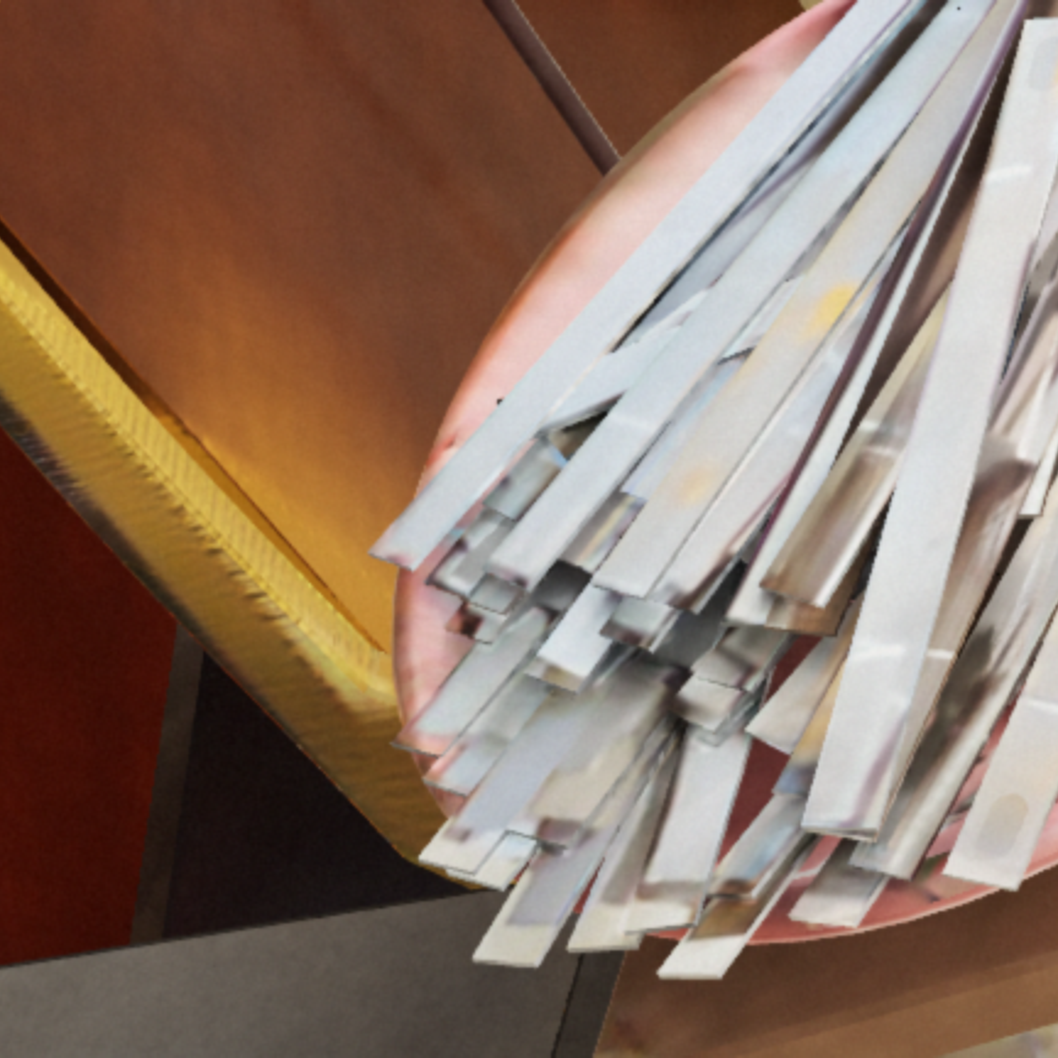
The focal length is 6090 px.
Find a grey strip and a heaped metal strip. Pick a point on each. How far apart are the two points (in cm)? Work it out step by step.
Grey strip: pixel (909, 591), depth ≈ 163.4 cm
Heaped metal strip: pixel (650, 395), depth ≈ 174.7 cm
Difference in the image plane ≈ 9.1 cm
Depth difference = 174.7 − 163.4 = 11.3 cm
Distance = √(difference in the image plane² + depth difference²) = √(9.1² + 11.3²) = 14.5 cm
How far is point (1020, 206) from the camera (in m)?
1.702
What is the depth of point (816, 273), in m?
1.741
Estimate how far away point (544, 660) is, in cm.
170.9
